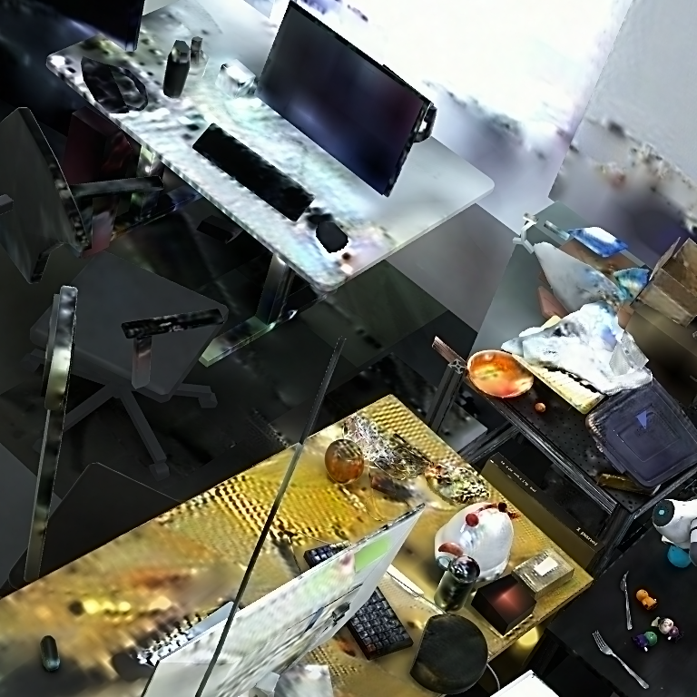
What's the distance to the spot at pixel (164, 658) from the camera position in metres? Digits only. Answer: 2.93
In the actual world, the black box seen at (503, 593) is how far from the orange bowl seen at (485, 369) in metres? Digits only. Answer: 0.77
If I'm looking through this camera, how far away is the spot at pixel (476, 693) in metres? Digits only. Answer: 4.58
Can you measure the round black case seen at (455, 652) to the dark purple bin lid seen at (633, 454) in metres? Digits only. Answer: 0.86
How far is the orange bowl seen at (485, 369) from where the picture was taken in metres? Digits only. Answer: 4.36
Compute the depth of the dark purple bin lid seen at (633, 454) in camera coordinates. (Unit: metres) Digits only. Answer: 4.17
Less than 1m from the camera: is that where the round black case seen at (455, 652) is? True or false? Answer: false
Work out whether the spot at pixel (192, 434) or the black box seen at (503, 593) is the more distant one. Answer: spot at pixel (192, 434)
